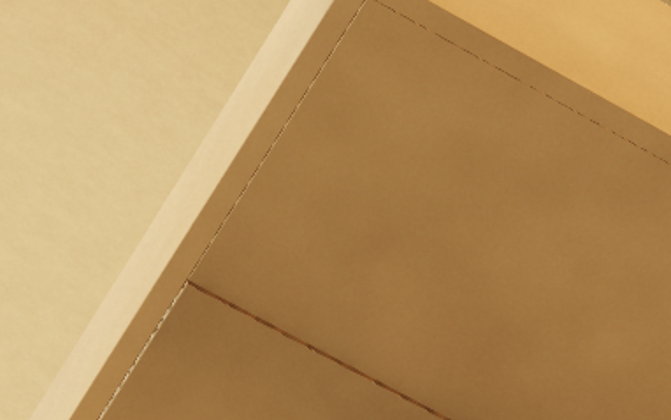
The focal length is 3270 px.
Q1. What's the camera depth reading for the spot at (666, 297), in cm? Say it as you would aloud.
A1. one hundred eleven centimetres

Q2. Is the spot at (222, 118) less than 60 centimetres out from the lens?
A2. no

Q3. What's the depth to the spot at (445, 241), in cm? Say it as you would aloud.
A3. one hundred eleven centimetres

